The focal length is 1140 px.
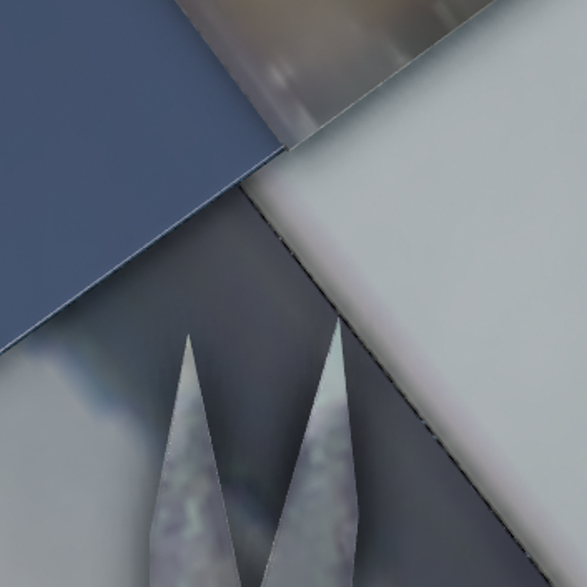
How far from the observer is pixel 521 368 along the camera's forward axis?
119mm

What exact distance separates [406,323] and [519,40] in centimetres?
3.2

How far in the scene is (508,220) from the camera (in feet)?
0.396

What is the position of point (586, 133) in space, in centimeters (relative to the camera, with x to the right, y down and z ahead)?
(3.0, -1.6, 12.2)

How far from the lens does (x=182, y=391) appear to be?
11.1 centimetres

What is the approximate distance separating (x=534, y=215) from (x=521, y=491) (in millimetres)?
28

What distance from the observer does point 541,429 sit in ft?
0.390

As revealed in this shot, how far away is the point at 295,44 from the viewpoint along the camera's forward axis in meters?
0.117

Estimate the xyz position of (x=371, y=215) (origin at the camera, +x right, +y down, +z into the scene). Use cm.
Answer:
(0.8, -0.8, 11.9)

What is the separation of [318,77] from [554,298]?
33 mm

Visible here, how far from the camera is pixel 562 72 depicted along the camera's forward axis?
0.402 feet

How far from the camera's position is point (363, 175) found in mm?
120

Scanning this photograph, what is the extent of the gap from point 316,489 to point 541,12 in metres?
0.055

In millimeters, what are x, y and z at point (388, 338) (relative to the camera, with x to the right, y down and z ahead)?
(10, 5, 118)

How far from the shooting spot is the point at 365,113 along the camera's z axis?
0.120 m

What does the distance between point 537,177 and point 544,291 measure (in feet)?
0.039

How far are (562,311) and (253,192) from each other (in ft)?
0.112

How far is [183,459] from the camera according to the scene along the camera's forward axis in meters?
0.111
